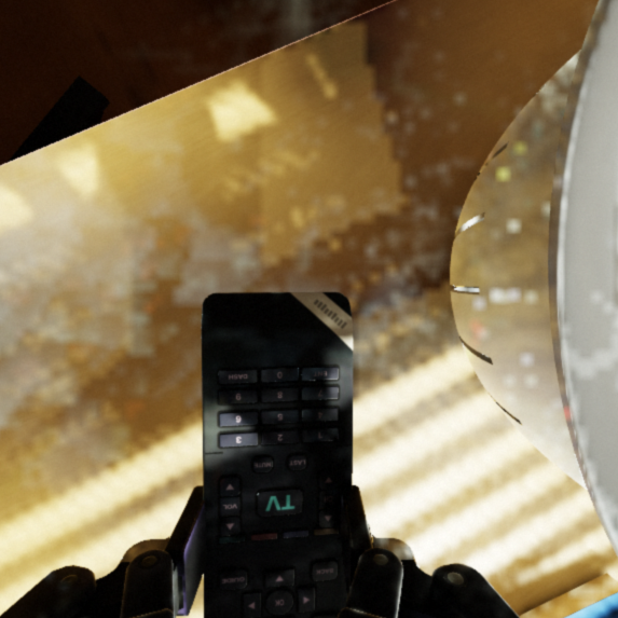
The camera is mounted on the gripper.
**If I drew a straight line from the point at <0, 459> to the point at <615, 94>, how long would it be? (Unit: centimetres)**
28.5 cm or so.

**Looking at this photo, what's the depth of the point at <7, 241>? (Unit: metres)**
Looks like 0.206 m.

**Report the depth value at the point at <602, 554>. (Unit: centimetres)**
The depth is 27.9 cm.

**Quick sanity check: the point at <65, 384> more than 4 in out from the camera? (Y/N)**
Y

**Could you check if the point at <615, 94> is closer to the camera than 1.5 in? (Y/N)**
N

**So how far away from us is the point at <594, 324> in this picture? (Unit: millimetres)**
The depth is 85 mm.

